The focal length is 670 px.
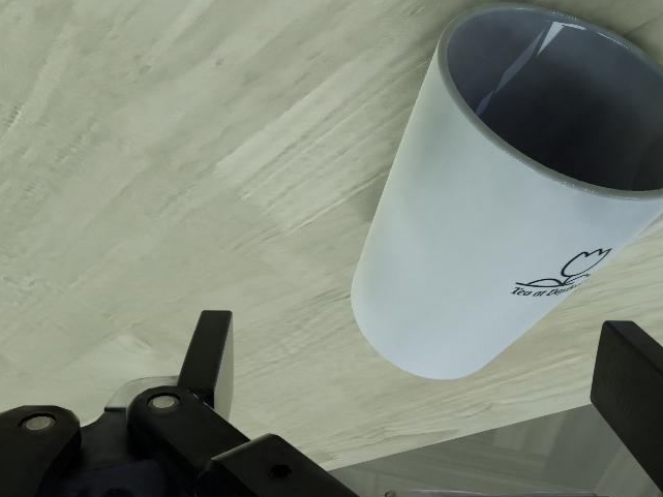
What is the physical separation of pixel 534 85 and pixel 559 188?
0.083 meters

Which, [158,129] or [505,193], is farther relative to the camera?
[158,129]

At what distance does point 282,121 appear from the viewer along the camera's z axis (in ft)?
0.930

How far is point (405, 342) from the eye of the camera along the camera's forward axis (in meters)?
0.260

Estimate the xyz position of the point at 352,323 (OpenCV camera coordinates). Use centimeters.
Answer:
(1.1, 4.2, 37.4)

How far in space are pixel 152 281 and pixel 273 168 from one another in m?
0.124

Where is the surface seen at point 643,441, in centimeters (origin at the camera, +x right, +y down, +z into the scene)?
(6.2, 3.9, 13.8)

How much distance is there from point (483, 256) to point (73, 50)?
19.1 centimetres

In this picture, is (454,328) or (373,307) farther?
(373,307)

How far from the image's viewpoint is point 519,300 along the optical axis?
8.65 inches

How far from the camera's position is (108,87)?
289mm

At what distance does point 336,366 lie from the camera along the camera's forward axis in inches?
16.00

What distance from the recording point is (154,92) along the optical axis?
28.6 centimetres

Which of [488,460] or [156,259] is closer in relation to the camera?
[156,259]

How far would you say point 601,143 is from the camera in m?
0.241

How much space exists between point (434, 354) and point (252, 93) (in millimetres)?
128

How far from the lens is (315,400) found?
1.441 ft

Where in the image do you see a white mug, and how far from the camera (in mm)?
(453, 231), 206 mm
